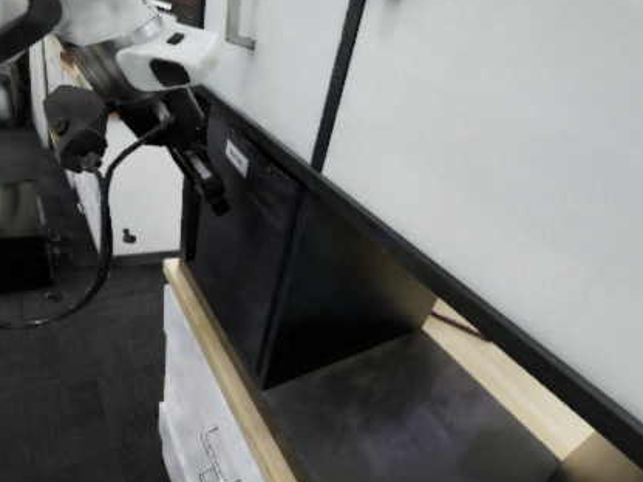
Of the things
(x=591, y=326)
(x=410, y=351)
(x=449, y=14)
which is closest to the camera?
(x=591, y=326)

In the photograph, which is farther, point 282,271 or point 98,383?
point 98,383

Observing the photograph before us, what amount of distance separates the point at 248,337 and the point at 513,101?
0.485 metres

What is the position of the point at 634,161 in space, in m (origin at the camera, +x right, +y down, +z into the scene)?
(0.153, -0.038, 0.161)

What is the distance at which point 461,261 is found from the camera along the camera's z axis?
0.243 meters

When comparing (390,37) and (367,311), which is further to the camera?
(367,311)

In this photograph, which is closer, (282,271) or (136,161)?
(282,271)

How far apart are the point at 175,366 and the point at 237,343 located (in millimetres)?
359

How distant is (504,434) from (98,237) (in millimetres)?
1990

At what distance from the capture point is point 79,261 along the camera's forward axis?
2.023m

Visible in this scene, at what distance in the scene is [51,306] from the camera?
172.5 cm

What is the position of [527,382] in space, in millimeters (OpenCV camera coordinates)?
(478, 328, 749)

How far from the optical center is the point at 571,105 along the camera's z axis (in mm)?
182

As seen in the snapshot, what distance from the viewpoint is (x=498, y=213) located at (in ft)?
0.717

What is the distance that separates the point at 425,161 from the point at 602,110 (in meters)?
0.111

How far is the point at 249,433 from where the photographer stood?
0.515m

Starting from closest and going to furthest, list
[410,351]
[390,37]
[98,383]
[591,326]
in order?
[591,326] → [390,37] → [410,351] → [98,383]

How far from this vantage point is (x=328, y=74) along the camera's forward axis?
1.129 ft

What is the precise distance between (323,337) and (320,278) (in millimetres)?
133

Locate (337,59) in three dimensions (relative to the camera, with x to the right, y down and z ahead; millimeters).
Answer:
(18, -159, 329)

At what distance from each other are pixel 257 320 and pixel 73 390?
1286mm

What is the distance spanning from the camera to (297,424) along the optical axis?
501 millimetres

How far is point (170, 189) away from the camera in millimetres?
1951
